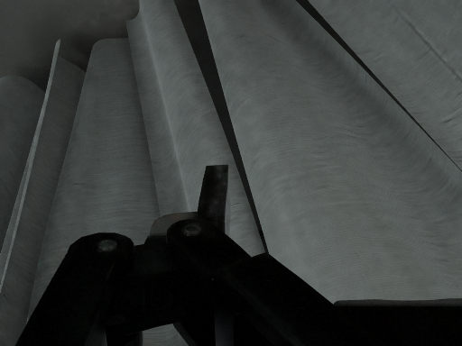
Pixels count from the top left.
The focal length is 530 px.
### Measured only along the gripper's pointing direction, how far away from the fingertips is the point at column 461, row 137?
Approx. 0.366 metres

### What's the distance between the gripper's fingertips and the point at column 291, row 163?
Approx. 0.388 metres

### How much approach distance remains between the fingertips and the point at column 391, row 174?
Approx. 0.374 metres

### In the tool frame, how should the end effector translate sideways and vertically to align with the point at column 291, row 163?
Right by 0.024 metres and down by 0.149 metres

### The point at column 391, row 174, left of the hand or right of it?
Right

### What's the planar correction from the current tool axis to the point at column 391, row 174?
Right by 0.135 metres and down by 0.168 metres

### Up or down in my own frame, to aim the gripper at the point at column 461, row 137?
Down

